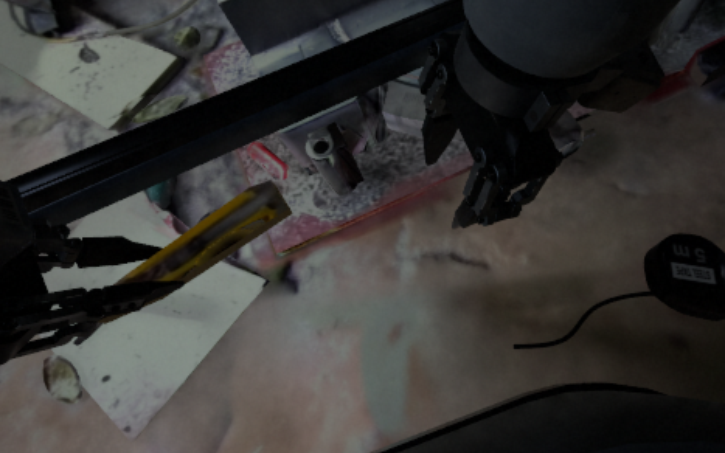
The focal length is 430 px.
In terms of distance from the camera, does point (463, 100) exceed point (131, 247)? No.
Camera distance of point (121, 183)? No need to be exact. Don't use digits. Seventeen inches.
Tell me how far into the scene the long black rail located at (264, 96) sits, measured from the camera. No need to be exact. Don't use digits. Sixteen inches.
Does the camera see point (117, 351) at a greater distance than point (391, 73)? Yes.
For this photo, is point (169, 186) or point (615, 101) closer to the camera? Point (615, 101).
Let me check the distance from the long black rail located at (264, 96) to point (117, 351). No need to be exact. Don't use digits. Thirteen inches.
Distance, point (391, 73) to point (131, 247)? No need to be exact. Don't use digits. Eleven inches.
